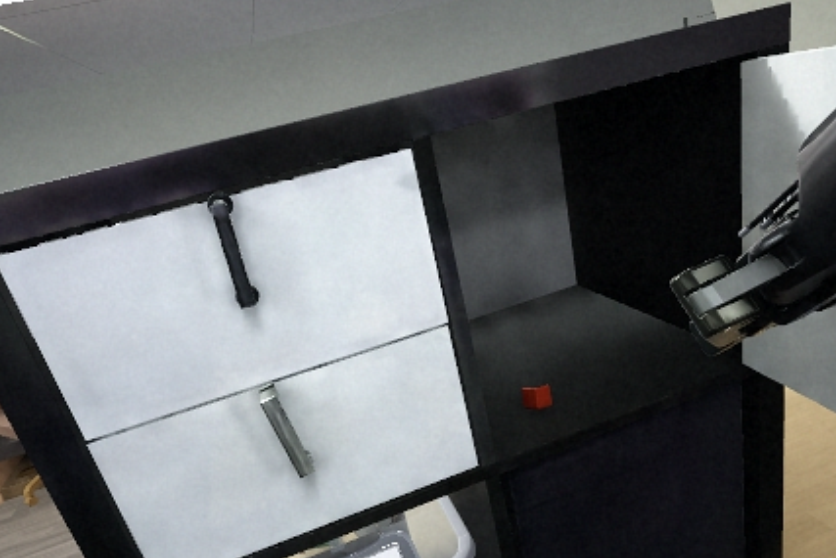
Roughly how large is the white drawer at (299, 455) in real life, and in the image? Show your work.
True size ≈ 32.8 cm
Opposite edges: (121, 514), (463, 402)
Size in pixels = sqrt((463 - 121)^2 + (514 - 402)^2) = 360 px
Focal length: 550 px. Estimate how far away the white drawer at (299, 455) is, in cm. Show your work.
Depth = focal length * true size / size in pixels = 550 * 32.8 / 360 = 50.1 cm
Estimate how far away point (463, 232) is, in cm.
90.4
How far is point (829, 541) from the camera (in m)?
0.84
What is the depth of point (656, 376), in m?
0.66
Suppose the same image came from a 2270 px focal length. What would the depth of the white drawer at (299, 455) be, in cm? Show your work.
Depth = focal length * true size / size in pixels = 2270 * 32.8 / 360 = 206.8 cm
